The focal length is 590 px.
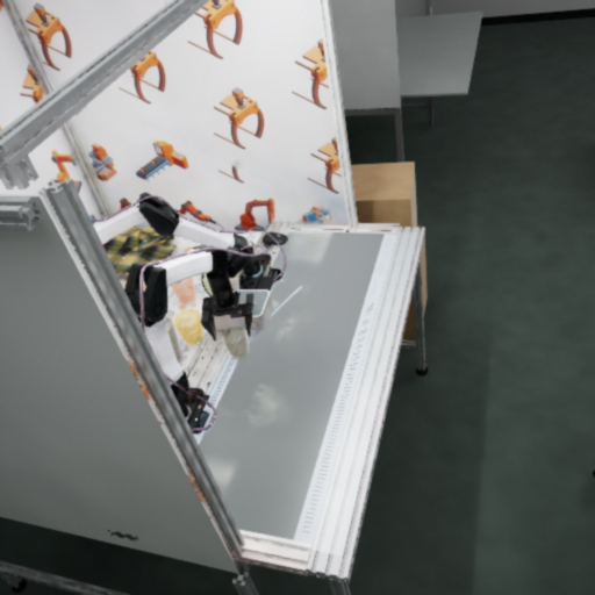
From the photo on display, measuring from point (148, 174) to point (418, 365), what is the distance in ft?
4.455

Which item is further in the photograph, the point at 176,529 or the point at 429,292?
the point at 429,292

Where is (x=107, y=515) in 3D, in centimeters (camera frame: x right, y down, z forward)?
(-43.1, 49.4, 134.5)

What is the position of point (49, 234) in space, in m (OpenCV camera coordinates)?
(-0.310, -0.079, 0.740)

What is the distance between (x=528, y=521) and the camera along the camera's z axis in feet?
6.614

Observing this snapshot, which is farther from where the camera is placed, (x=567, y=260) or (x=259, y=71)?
(x=567, y=260)

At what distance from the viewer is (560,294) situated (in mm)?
2783

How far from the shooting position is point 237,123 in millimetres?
2023

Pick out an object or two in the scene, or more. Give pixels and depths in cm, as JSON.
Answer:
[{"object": "short amber glass", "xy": [192, 334], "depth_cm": 178.6}]

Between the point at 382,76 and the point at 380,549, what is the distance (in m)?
2.083

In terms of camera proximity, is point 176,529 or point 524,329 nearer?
point 176,529

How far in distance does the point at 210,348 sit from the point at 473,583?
3.697 feet

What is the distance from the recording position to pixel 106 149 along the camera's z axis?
226.1cm

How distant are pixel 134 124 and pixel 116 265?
0.513 m

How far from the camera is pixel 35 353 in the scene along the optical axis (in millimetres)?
949

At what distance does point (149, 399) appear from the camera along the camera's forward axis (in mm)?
962

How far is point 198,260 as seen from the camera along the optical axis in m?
1.493

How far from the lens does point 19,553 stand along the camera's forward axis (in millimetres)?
2253
